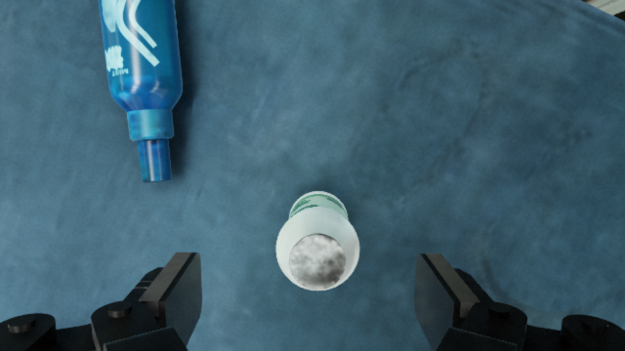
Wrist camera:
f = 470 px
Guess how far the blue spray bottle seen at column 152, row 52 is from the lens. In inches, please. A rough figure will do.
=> 10 in
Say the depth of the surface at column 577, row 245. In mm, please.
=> 301 mm
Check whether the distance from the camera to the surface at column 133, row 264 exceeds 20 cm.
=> yes
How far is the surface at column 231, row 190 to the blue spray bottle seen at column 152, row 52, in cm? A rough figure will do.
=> 10 cm
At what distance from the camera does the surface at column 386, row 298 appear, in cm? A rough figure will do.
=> 31 cm
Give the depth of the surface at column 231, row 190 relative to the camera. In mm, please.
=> 301 mm
